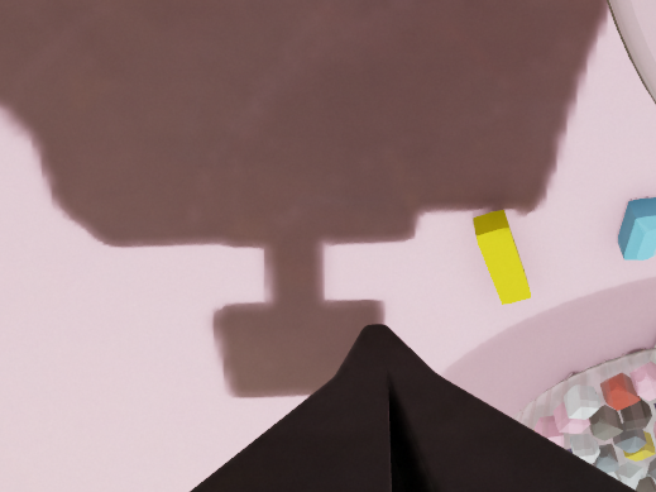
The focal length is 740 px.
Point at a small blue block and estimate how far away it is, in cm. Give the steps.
Position in the image: (652, 223)
Endpoints: (643, 198), (643, 260)
Size in pixels = 260 − 198 = 62 px
Physical size ≈ 1.5 cm
Distance = focal length × physical size / size in pixels = 740 × 1.5 / 62 = 17.9 cm
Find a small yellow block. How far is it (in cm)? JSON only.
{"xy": [507, 253], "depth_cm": 17.7}
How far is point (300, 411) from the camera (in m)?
0.090
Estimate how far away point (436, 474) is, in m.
0.072
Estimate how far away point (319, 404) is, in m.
0.093
